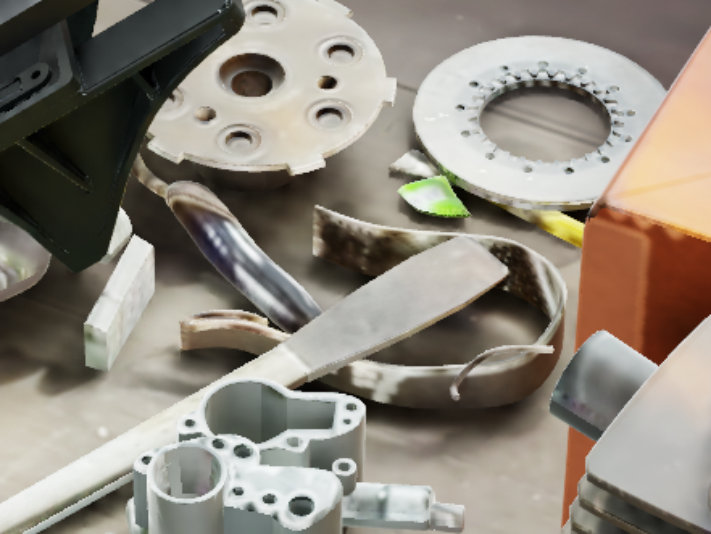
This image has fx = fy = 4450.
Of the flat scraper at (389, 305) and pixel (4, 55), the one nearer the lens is pixel (4, 55).
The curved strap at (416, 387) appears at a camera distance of 1.7 metres.
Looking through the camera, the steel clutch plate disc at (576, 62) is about 1.8 metres away.
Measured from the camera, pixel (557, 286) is 1.7 metres away.
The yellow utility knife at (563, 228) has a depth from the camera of 1.8 metres.
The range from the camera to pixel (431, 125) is 1.8 metres.
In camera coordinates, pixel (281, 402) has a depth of 1.6 metres.
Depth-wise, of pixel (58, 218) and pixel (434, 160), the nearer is pixel (58, 218).
